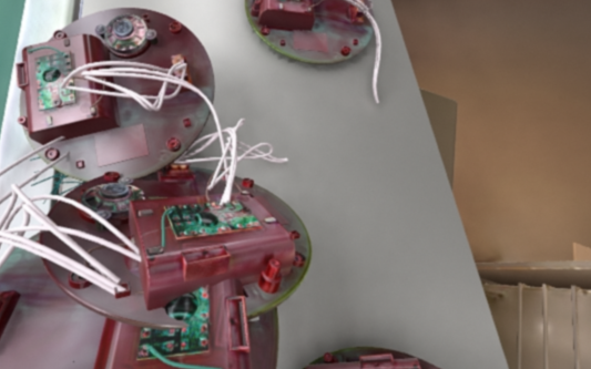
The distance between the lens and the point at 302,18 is 24 cm.
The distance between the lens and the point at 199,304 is 8 cm.
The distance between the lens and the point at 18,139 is 15 cm.
